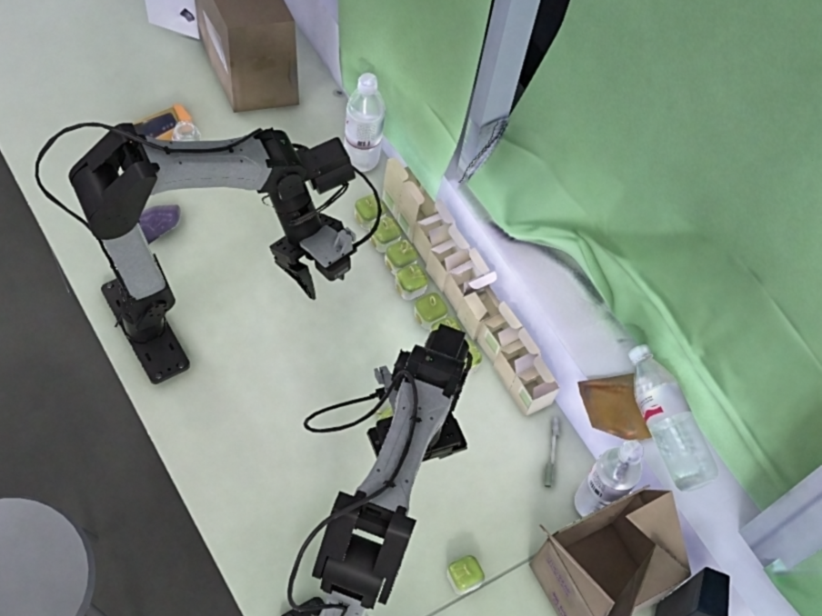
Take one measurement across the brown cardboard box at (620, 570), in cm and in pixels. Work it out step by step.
Real size ≈ 16.1 cm
Edge pixels: (592, 512), (640, 611)
Size in pixels = sqrt((640 - 592)^2 + (611 - 512)^2) = 110 px
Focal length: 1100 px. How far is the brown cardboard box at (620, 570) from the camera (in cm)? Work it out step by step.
Depth = focal length * real size / size in pixels = 1100 * 16.1 / 110 = 161.0 cm
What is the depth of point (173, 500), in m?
2.44
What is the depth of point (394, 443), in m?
1.24
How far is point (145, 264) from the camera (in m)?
1.57
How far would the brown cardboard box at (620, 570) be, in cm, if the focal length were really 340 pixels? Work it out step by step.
Depth = focal length * real size / size in pixels = 340 * 16.1 / 110 = 49.8 cm
